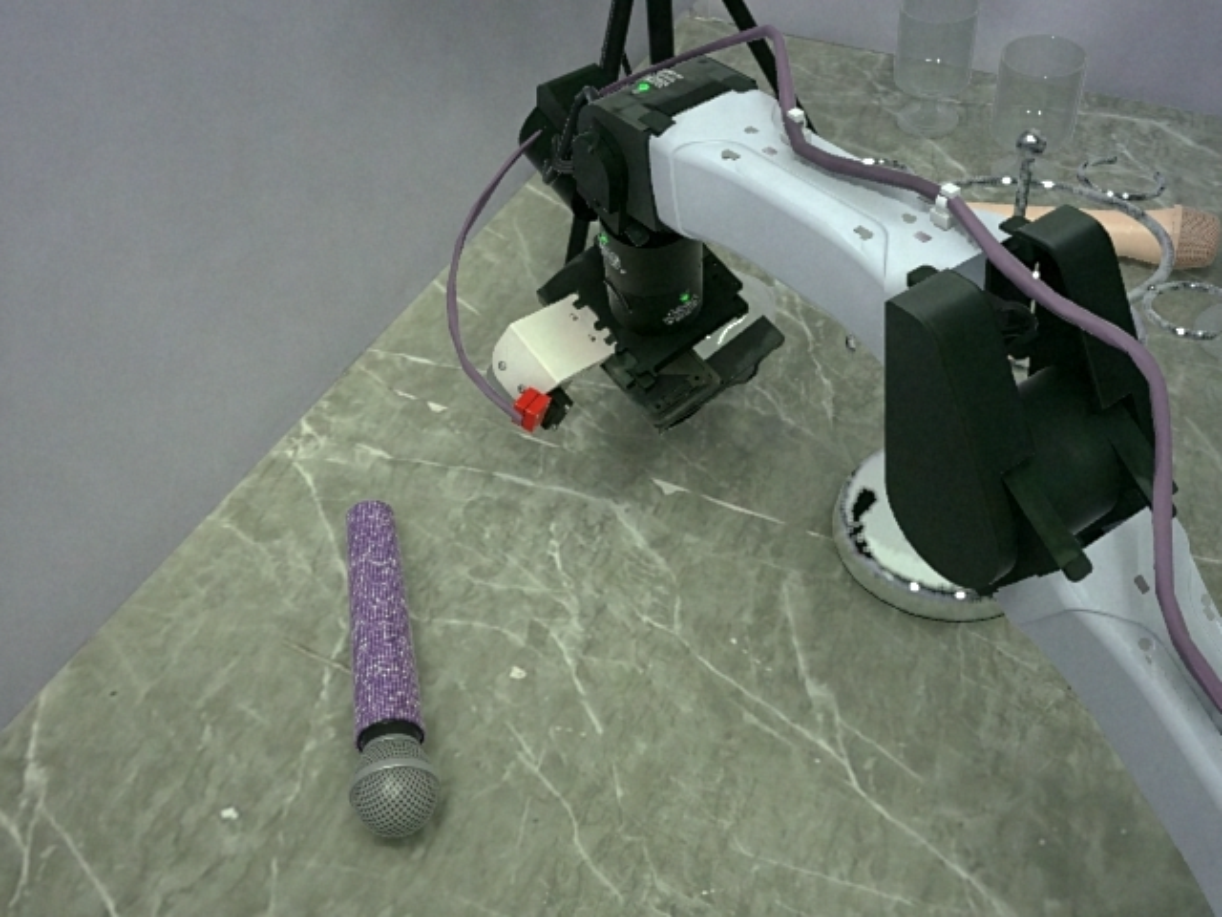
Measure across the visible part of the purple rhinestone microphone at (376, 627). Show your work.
Actual size ≈ 3.7 cm
Endpoints: (349, 629), (410, 626)
Apparent size = √((410 − 349)² + (629 − 626)²) = 61 px
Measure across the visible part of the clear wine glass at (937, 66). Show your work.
Actual size ≈ 6.7 cm
Endpoints: (893, 63), (971, 70)
Apparent size = √((971 − 893)² + (70 − 63)²) = 78 px
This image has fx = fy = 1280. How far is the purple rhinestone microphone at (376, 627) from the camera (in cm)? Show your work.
Distance from the camera = focal length × actual size ÷ apparent size = 1280 × 3.7 ÷ 61 = 77.6 cm
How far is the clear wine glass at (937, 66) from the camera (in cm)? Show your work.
Distance from the camera = focal length × actual size ÷ apparent size = 1280 × 6.7 ÷ 78 = 109.9 cm
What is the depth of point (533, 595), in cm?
83.3
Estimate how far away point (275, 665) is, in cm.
81.1
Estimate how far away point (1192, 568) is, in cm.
49.4
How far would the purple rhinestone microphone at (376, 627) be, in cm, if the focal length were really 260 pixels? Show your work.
Distance from the camera = focal length × actual size ÷ apparent size = 260 × 3.7 ÷ 61 = 15.8 cm
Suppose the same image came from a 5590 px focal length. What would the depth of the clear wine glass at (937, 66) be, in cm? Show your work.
Distance from the camera = focal length × actual size ÷ apparent size = 5590 × 6.7 ÷ 78 = 480.2 cm
